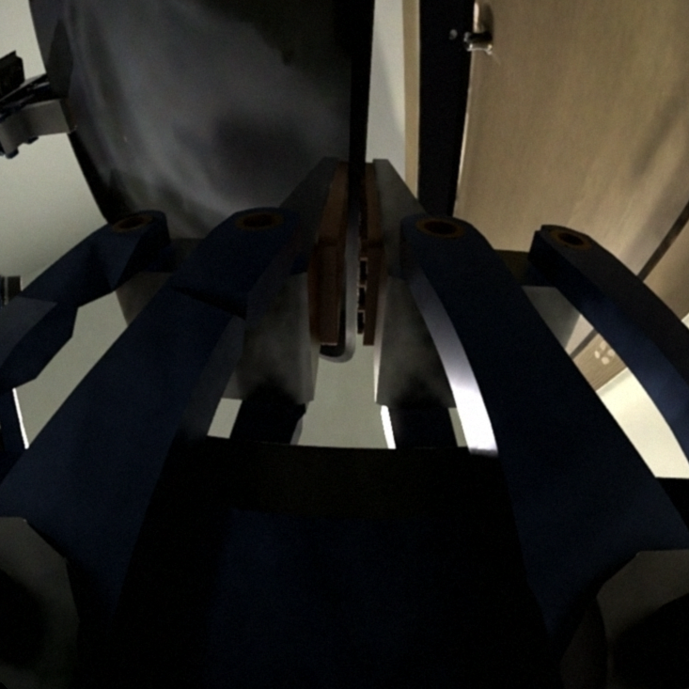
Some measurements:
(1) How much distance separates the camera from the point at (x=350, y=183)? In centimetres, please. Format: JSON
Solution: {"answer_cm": 8.8}
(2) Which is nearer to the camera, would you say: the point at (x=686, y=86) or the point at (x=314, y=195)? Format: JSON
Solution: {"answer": "point at (x=314, y=195)"}
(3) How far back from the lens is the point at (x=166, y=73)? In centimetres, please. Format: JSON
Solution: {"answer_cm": 10.8}
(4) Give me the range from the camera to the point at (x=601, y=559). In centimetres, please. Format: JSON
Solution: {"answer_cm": 1.2}
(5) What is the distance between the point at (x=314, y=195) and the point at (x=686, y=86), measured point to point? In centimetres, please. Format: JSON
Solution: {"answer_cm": 52.5}
